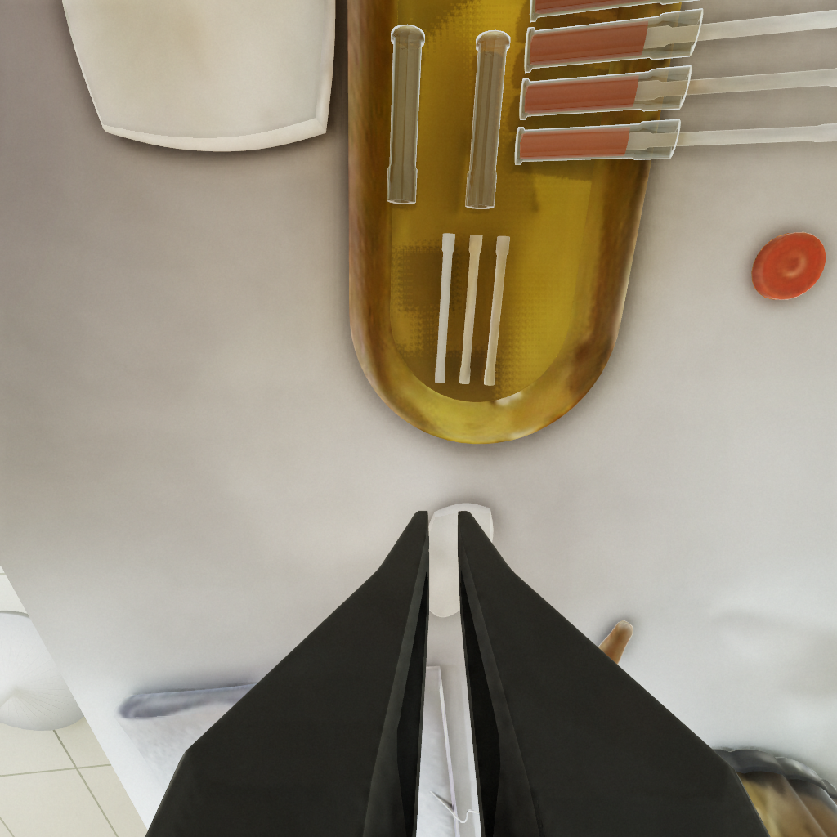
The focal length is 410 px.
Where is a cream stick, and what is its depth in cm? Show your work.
Position in the image: (501, 264)
Edges: (488, 385), (503, 236)
Span in the image = √((503 − 488)² + (385 − 236)²) = 150 px
Physical span ≈ 5.0 cm
Depth = focal length × physical span ÷ span in the image = 410 × 5.0 ÷ 150 = 13.7 cm
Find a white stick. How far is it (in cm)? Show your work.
Position in the image: (446, 289)
Edges: (438, 382), (449, 233)
Span in the image = √((449 − 438)² + (382 − 233)²) = 149 px
Physical span ≈ 5.0 cm
Depth = focal length × physical span ÷ span in the image = 410 × 5.0 ÷ 149 = 13.8 cm
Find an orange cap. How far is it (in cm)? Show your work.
Position in the image: (772, 276)
Edges: (788, 233), (788, 298)
Span in the image = 298 − 233 = 65 px
Physical span ≈ 2.1 cm
Depth = focal length × physical span ÷ span in the image = 410 × 2.1 ÷ 65 = 13.2 cm
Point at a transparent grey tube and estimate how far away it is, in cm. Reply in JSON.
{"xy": [406, 59], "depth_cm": 11.7}
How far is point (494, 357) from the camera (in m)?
0.148
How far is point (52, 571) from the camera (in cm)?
18.7
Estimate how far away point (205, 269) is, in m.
0.146
